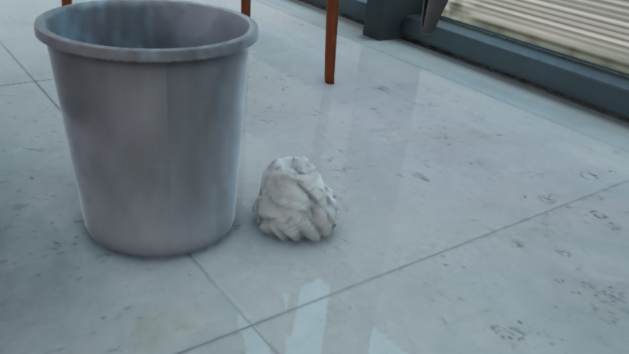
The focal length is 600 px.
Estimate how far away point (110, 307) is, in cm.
60.4
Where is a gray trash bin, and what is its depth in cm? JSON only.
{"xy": [179, 66], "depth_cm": 55.8}
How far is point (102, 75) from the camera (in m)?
0.557
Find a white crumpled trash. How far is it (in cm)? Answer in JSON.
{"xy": [305, 204], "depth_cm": 69.3}
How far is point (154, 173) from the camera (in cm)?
61.6
